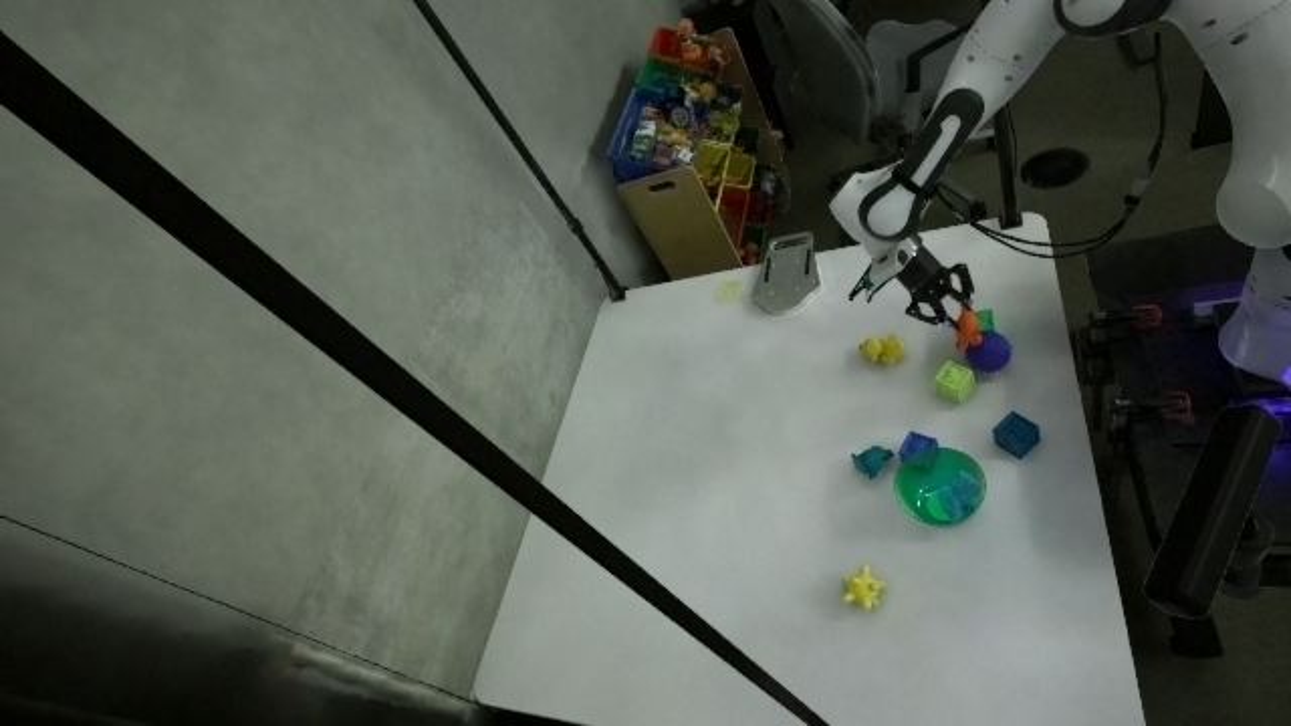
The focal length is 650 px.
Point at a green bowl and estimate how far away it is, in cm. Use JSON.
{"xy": [934, 470], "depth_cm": 123.4}
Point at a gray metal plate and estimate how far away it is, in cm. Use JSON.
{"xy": [795, 267], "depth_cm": 174.1}
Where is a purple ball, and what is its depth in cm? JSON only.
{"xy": [981, 357], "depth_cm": 128.6}
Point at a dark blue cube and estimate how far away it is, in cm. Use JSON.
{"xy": [1013, 434], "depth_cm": 118.5}
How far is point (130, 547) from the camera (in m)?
0.933
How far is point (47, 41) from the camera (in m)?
0.909
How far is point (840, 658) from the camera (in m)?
1.144
